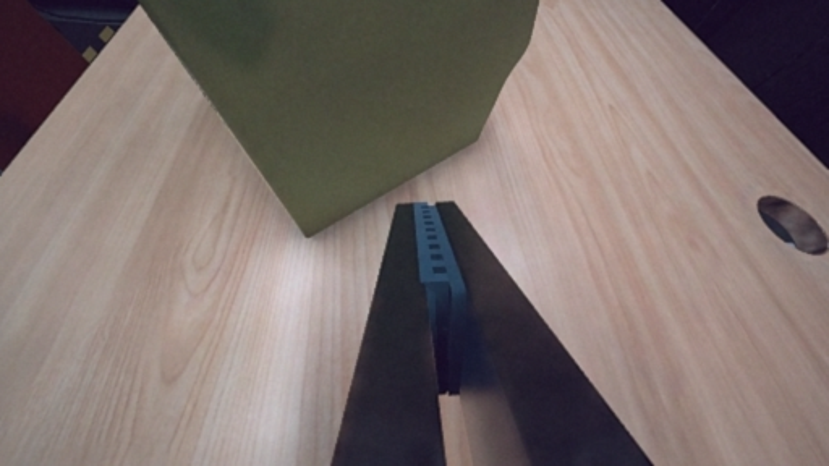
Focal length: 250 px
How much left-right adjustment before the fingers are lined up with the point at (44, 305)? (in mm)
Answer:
It's 172 millimeters to the left.
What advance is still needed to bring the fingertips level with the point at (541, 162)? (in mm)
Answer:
119 millimeters in the pointing direction.
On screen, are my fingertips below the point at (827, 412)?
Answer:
No.
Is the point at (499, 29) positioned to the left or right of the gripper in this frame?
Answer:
Right, I think.
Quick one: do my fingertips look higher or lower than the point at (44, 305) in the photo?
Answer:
In the photo, the fingertips appear higher than the point at (44, 305).
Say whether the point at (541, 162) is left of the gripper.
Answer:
no
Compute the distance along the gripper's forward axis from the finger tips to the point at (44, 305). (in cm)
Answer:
Roughly 2.7 centimeters ahead of the tips.
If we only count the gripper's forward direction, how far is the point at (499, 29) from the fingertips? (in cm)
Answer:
That'd be 6.9 centimeters.
